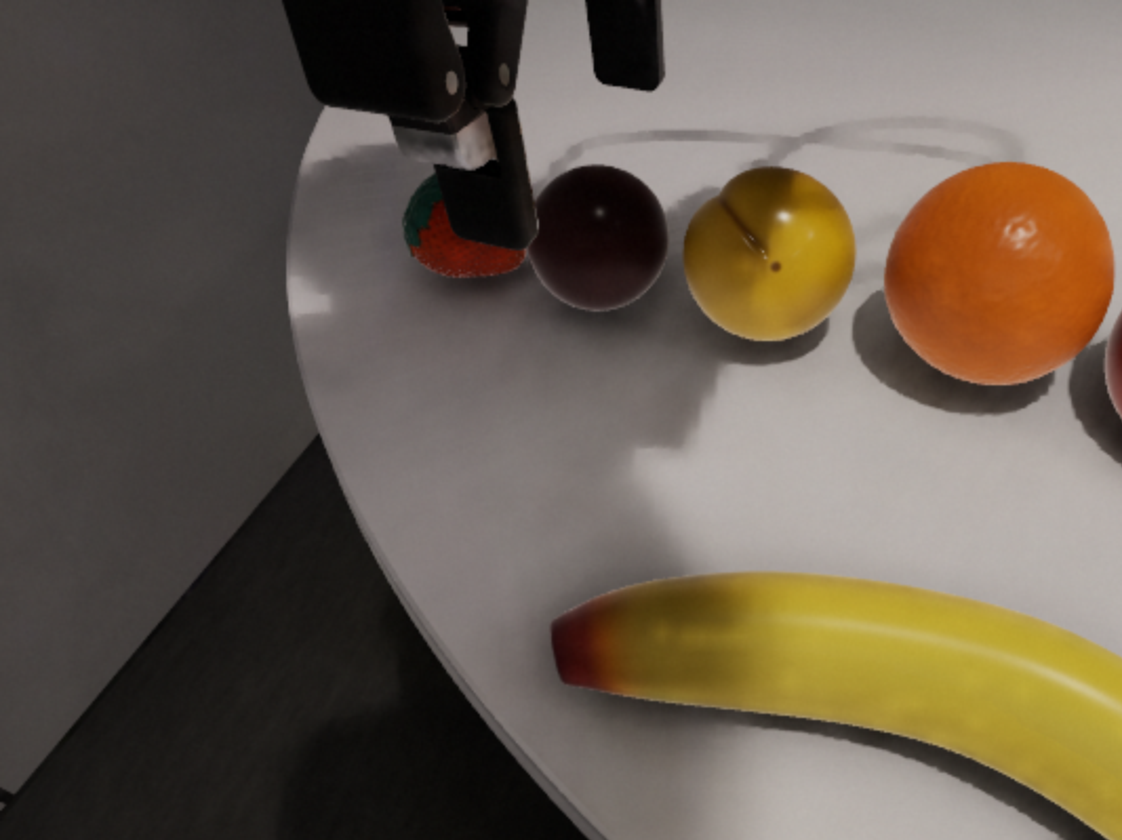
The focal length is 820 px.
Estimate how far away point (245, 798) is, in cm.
91.7
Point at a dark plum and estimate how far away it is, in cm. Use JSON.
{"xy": [594, 249], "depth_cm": 28.5}
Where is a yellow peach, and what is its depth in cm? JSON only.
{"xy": [739, 260], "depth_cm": 26.5}
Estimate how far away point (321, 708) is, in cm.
98.5
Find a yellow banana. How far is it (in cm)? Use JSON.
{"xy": [1045, 687], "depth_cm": 17.6}
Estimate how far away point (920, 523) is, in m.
0.250
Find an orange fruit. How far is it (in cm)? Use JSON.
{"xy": [1045, 289], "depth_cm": 23.8}
